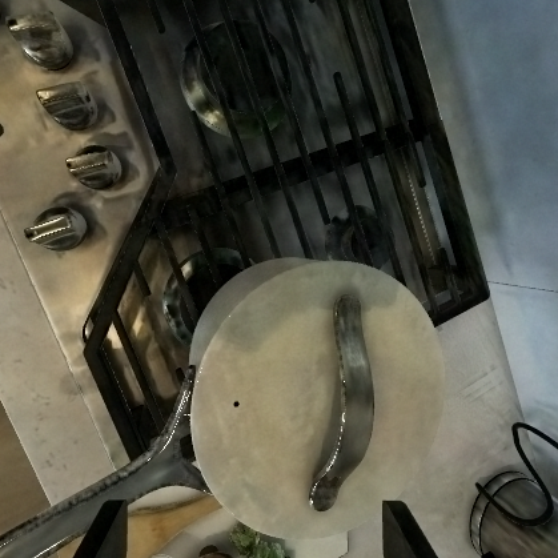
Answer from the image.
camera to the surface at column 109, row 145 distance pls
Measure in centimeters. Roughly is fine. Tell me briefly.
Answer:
Close to 29 cm.
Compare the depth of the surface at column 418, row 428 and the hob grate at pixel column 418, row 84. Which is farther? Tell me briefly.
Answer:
Looks like the hob grate at pixel column 418, row 84.
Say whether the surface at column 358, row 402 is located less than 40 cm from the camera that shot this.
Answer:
yes
